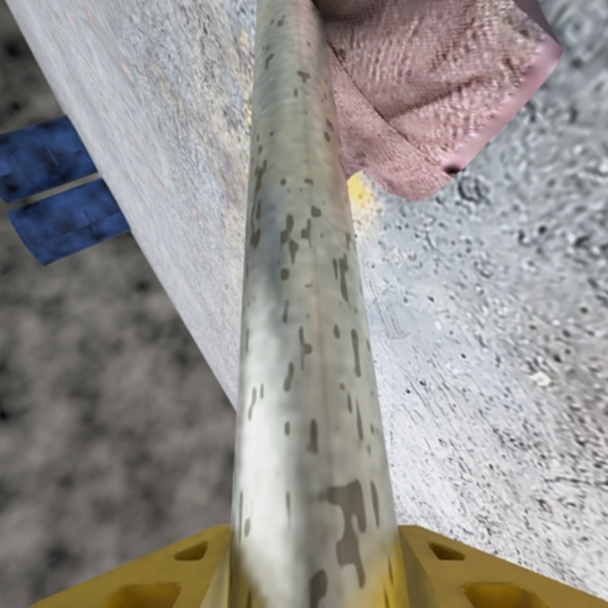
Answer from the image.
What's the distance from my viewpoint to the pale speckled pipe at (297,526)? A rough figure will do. 6 centimeters
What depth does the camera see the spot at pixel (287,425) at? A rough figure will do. 7 centimeters
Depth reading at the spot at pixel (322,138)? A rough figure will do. 12 centimeters
